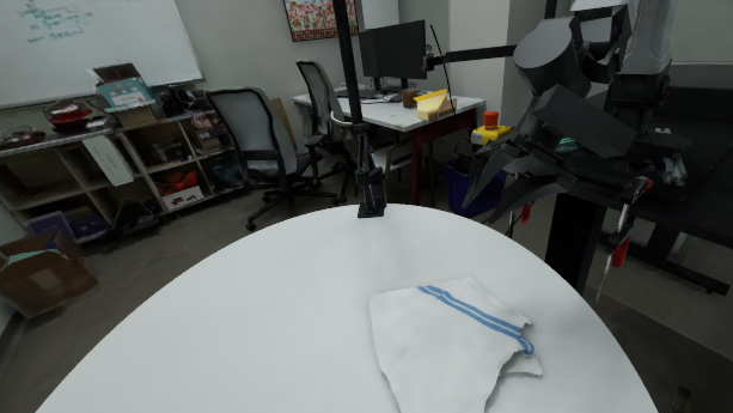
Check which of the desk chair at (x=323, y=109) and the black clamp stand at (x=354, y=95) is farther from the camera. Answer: the desk chair
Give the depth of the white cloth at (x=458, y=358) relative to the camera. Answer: roughly 40.9 cm
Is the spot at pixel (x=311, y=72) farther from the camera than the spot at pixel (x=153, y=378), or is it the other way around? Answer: the spot at pixel (x=311, y=72)
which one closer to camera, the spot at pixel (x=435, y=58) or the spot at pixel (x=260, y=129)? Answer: the spot at pixel (x=435, y=58)
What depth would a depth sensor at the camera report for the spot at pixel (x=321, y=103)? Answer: roughly 206.0 cm
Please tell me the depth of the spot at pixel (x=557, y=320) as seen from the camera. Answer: roughly 44.4 cm
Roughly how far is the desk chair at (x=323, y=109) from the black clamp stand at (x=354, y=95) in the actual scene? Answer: roughly 155.8 cm
